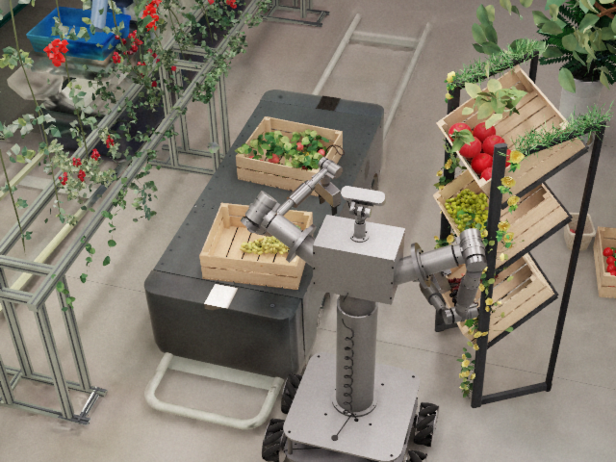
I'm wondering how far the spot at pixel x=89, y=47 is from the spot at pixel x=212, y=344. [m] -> I get 2.07 m.
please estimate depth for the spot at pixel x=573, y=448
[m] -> Roughly 4.01 m from the viewpoint.
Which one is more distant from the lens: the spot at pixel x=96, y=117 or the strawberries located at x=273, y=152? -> The spot at pixel x=96, y=117 sits farther back.
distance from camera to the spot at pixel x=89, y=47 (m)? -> Somewhere near 5.30 m.
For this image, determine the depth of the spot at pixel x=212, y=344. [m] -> That's 4.20 m.
